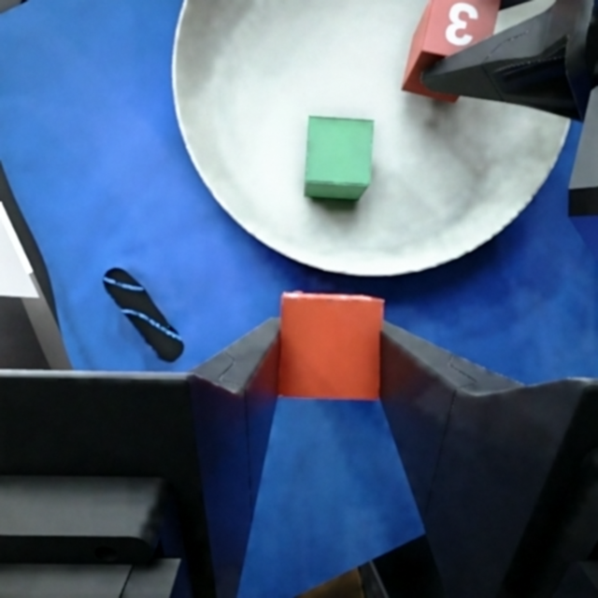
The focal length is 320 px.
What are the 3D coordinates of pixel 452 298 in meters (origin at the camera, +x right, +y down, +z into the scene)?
(0.089, 0.000, 0.187)

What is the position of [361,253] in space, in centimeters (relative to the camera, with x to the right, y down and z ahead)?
(3.4, -2.5, 17.8)

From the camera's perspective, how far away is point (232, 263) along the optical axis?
18.6cm

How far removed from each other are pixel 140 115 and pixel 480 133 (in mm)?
194

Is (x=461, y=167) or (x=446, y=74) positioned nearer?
(x=446, y=74)

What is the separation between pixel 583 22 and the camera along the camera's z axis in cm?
8.7

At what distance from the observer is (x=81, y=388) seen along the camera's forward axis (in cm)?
3.5

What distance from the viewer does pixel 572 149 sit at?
0.607 feet

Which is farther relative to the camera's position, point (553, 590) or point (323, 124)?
point (323, 124)

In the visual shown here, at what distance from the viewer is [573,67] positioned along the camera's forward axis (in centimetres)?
9.2

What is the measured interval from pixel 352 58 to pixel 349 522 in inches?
10.52

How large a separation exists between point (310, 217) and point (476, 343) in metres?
0.121

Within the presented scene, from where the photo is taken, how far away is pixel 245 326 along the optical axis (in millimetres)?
187

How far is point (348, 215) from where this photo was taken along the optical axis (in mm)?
182

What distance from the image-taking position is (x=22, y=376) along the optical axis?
3.5 centimetres

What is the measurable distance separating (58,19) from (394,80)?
0.636 ft

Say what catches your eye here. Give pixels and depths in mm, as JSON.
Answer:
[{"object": "green cube", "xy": [340, 164], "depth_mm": 155}, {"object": "red cube", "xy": [316, 329], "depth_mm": 94}]

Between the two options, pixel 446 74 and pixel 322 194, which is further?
pixel 322 194
